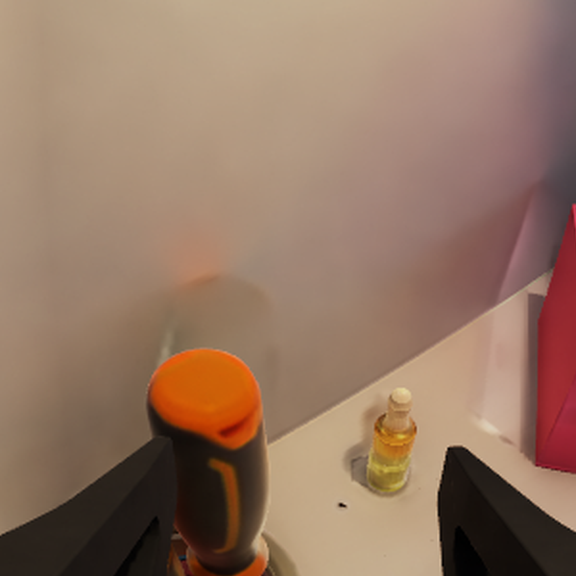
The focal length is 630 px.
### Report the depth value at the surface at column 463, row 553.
0.096 metres

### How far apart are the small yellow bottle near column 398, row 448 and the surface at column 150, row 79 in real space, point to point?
0.148 metres

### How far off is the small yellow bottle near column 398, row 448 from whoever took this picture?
0.216 metres

